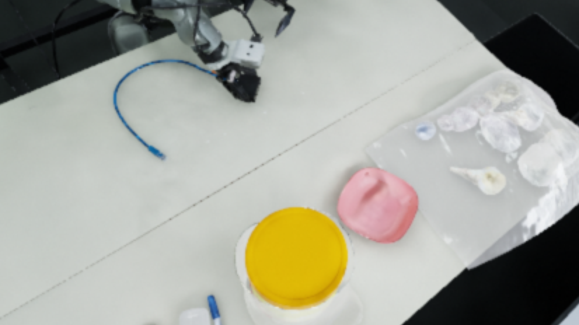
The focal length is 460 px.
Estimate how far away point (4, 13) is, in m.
1.965
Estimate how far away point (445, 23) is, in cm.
115.8
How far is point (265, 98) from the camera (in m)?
0.990
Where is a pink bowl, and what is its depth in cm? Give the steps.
Location: (377, 208)
Opposite edges: (343, 188), (411, 222)
Size in the image = sqrt((411 - 343)^2 + (222 - 188)^2) = 76 px
Real size: about 14.3 cm
Distance from the camera = focal length * real size / size in the image = 460 * 14.3 / 76 = 86.6 cm
